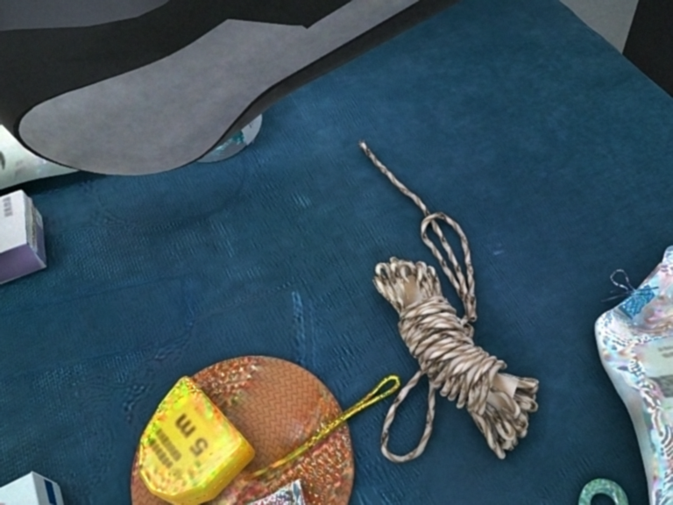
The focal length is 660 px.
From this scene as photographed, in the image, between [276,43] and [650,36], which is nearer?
[276,43]

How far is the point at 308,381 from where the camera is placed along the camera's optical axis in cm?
49.3

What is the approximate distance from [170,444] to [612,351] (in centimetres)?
31.3

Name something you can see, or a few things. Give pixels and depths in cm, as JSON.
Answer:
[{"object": "green brush", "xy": [594, 487], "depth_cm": 42.8}, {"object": "blue binder clip", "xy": [635, 302], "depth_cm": 47.6}, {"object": "beige rope", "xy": [456, 264], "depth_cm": 53.2}]

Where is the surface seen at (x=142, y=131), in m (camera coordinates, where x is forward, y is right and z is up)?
(0.213, -0.063, 0.039)

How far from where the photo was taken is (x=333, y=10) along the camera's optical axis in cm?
17.3

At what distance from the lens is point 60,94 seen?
7.79 inches

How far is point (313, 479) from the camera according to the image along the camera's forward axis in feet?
1.489

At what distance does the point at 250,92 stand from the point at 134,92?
0.035 meters

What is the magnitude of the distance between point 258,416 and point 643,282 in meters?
0.303

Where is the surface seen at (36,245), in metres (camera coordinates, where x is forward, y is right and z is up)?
(0.570, -0.261, 0.006)

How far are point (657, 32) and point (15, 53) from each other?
0.745 m

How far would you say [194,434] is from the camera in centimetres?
44.6

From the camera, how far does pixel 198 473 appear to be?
432 millimetres

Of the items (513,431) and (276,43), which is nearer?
(276,43)

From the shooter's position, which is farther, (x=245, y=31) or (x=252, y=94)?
(x=252, y=94)

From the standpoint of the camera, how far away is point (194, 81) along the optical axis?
19.7 centimetres

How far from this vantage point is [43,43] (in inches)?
7.39
